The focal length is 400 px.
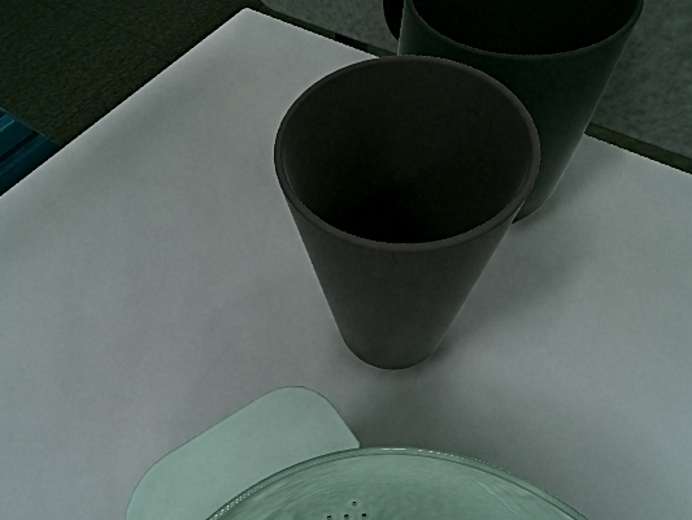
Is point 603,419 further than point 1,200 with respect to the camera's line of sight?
No

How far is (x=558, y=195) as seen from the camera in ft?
0.913

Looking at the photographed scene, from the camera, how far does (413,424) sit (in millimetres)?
216

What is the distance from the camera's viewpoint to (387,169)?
17.3 cm

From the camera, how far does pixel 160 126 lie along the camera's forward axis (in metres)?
0.343

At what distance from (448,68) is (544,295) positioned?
169mm

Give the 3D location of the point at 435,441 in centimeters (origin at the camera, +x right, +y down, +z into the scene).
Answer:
(4.7, 9.6, 21.1)

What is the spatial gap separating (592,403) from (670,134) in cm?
19.8

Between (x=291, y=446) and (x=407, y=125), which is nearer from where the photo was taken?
(x=291, y=446)

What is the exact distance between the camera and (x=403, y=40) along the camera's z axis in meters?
0.201

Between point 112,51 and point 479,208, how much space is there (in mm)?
1684

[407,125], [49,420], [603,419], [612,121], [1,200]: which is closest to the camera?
[407,125]

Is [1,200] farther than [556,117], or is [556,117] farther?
[1,200]

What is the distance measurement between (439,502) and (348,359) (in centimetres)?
8.8

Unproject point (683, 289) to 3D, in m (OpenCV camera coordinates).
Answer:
(0.202, 0.018, 0.240)

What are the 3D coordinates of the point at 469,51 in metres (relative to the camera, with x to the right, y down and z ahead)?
(0.052, -0.087, 0.167)

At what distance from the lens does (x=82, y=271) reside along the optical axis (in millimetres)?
279

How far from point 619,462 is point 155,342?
10.49 inches

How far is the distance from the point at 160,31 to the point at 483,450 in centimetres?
170.5

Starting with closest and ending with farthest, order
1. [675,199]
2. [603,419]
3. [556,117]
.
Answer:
[556,117]
[603,419]
[675,199]

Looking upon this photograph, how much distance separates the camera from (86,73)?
1.350 metres

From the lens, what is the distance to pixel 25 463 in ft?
0.725

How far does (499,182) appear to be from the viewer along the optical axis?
0.440 feet
